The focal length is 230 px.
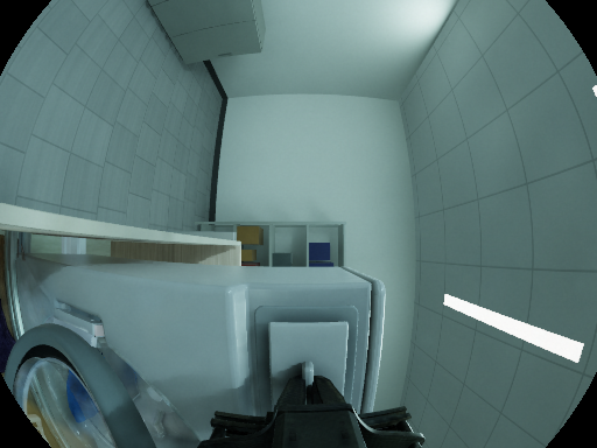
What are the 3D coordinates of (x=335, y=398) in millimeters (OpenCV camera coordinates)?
(19, 90, 94)

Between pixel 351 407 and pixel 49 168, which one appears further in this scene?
pixel 49 168

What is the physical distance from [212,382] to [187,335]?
37 millimetres

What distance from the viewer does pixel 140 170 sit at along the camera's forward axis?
4.951 feet

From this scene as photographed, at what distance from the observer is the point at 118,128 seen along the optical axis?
1174 millimetres

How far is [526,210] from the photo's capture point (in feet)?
3.507

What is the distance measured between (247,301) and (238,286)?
0.046 feet

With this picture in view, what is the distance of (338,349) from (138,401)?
0.343 m

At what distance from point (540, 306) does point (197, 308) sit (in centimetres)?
191.8

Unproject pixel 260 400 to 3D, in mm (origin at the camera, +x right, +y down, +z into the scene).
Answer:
(-28, 131, 133)

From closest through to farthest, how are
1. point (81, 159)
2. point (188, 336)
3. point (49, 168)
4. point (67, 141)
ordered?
point (188, 336), point (49, 168), point (67, 141), point (81, 159)

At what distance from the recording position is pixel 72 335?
0.107m

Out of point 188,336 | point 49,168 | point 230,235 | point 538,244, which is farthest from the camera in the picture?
point 538,244

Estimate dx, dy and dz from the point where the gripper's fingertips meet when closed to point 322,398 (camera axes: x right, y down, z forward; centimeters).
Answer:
(0.6, -1.4, -2.9)

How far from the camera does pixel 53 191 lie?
27.28 inches

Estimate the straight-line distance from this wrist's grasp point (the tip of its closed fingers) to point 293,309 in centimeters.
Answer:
5.3

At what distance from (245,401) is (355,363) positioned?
84 millimetres

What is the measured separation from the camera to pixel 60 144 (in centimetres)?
69.5

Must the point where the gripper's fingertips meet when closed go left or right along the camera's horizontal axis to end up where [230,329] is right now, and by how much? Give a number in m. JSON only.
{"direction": "left", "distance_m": 0.048}

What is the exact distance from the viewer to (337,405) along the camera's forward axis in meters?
0.063

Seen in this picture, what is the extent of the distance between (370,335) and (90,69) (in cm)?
178.8

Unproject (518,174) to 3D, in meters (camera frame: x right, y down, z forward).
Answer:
(1.643, -0.370, 1.126)

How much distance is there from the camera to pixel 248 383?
13.5 cm

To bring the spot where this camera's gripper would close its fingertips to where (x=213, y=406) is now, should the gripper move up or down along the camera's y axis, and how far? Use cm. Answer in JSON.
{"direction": "down", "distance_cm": 2.5}

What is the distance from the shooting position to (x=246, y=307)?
5.64 inches

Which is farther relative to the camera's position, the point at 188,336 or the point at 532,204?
the point at 532,204
